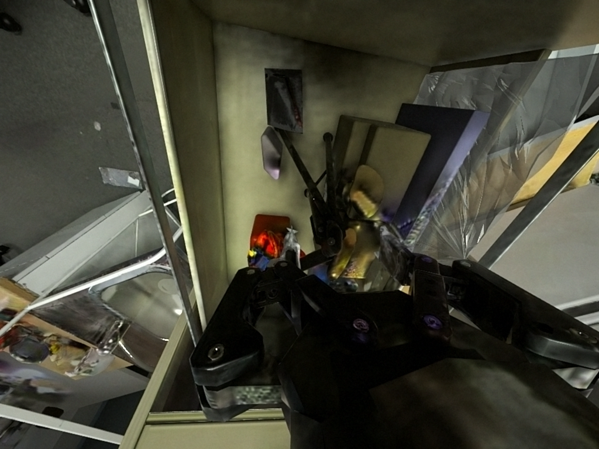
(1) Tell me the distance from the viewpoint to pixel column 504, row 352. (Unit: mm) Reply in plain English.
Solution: Close to 68 millimetres.
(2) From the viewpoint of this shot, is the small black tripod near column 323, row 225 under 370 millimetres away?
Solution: Yes
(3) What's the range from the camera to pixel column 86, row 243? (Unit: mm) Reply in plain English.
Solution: It's about 964 millimetres away.
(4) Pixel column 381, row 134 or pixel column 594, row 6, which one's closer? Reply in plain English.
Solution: Pretty sure it's pixel column 594, row 6.
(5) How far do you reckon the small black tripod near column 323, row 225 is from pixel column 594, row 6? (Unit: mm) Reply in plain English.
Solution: Roughly 203 millimetres in a straight line.
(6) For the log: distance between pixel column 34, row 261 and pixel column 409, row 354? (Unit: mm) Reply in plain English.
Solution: Best guess: 1321 millimetres.
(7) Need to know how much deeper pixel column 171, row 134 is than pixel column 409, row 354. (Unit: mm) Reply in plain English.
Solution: Estimated 120 millimetres.
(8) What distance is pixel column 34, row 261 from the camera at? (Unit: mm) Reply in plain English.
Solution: Close to 806 millimetres.
